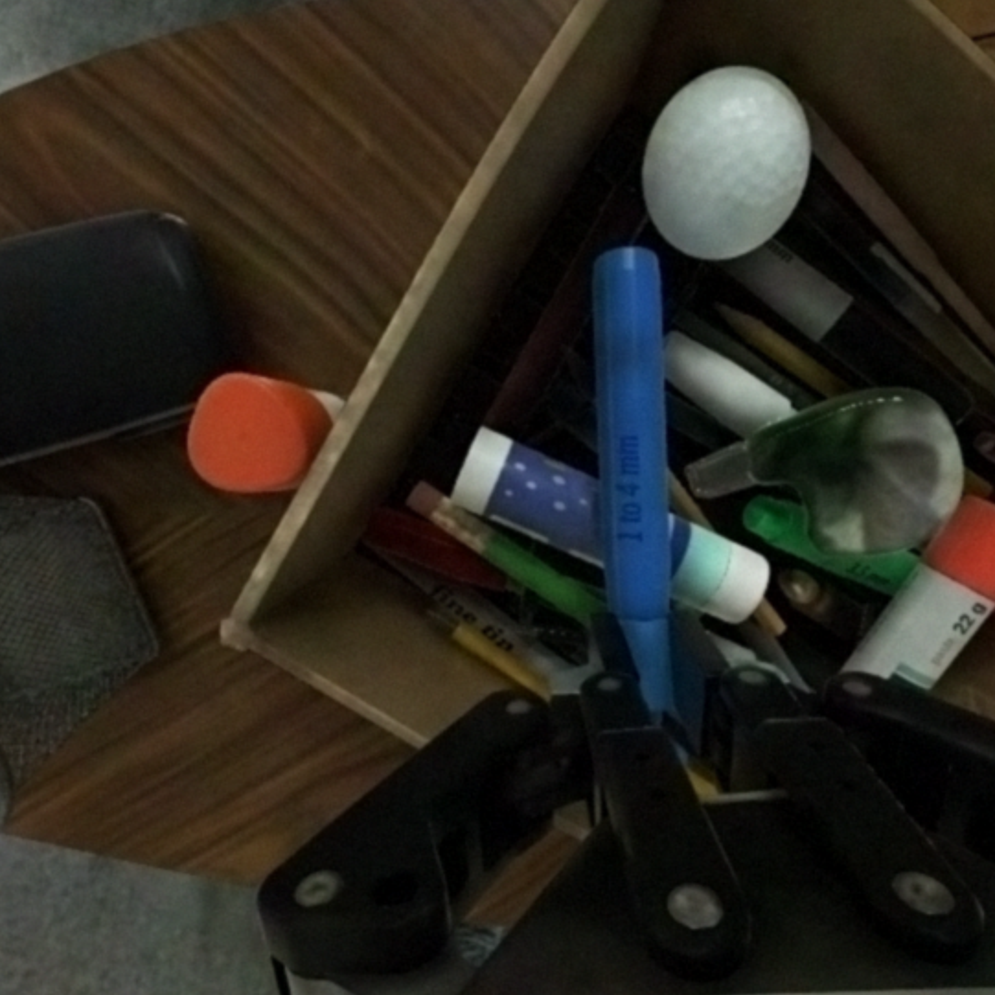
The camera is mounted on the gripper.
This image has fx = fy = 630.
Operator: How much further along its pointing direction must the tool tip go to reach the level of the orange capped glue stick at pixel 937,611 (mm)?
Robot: 30
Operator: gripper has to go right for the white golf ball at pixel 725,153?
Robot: Yes
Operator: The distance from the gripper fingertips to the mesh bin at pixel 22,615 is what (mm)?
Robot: 247
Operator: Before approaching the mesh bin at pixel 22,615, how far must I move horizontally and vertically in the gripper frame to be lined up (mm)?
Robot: left by 228, down by 23
